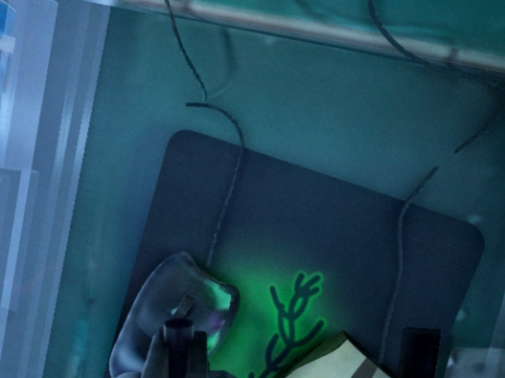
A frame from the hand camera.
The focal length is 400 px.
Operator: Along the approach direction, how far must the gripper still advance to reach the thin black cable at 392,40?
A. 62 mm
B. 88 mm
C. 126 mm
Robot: A
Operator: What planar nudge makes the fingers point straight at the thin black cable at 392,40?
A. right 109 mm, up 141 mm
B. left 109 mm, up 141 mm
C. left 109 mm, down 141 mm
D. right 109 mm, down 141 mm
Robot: A
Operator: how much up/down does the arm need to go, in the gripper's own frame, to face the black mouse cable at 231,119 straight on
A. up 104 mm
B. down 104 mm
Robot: A
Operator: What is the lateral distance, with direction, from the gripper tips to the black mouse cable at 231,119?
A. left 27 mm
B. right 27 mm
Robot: B
